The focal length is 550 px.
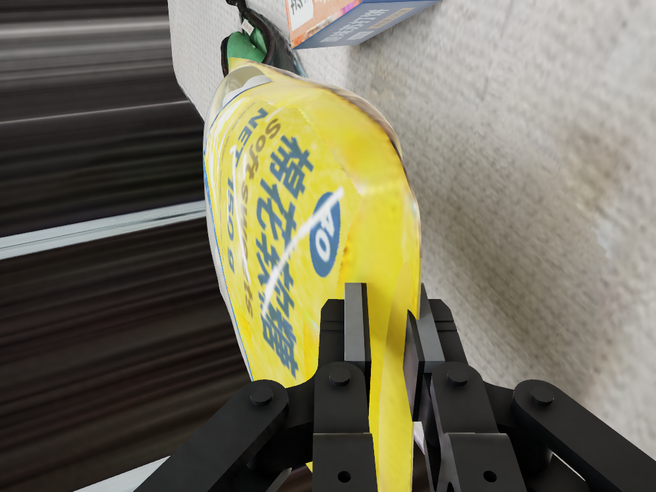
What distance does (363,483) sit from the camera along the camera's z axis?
3.98 inches

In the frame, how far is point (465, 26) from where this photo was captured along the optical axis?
0.893ft

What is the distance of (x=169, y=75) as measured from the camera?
3.523 ft

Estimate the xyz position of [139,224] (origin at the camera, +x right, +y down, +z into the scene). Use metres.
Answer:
(-0.332, -0.038, 0.970)

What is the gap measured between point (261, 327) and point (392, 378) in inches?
2.80

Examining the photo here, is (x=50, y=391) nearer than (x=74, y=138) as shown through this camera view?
Yes

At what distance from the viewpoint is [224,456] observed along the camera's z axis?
0.112 metres

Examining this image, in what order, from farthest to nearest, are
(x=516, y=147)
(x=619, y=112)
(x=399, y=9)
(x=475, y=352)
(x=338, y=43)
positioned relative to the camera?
(x=338, y=43) → (x=475, y=352) → (x=399, y=9) → (x=516, y=147) → (x=619, y=112)

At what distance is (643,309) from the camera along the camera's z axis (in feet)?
0.711

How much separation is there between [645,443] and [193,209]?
2.891 ft

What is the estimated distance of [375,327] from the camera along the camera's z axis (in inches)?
6.84

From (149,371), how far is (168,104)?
0.556 meters

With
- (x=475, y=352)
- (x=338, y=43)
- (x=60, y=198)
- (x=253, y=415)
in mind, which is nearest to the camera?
(x=253, y=415)

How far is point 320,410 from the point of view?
12.2cm

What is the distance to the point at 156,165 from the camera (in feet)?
3.356

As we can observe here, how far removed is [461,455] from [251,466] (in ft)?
0.169

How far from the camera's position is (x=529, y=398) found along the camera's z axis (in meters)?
0.125

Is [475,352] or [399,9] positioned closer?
[399,9]

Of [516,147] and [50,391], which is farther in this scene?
[50,391]

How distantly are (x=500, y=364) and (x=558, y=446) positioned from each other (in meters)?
0.196

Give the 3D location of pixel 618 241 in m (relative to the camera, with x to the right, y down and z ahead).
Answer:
(0.117, -0.002, 0.220)

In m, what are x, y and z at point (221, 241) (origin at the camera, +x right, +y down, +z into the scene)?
(-0.047, -0.002, 0.243)

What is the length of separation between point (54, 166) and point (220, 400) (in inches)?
21.57
